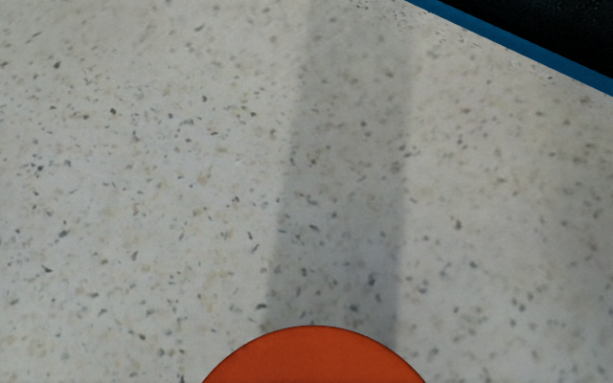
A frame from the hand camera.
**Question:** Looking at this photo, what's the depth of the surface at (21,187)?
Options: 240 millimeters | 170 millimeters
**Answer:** 240 millimeters

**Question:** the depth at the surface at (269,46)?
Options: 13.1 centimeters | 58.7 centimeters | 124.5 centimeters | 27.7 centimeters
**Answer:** 27.7 centimeters

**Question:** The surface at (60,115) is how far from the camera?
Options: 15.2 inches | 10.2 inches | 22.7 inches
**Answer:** 10.2 inches

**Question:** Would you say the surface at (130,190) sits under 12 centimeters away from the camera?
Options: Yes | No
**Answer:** No

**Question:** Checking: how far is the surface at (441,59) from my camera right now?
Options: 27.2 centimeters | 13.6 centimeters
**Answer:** 27.2 centimeters

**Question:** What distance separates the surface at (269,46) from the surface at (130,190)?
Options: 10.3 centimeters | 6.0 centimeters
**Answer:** 10.3 centimeters

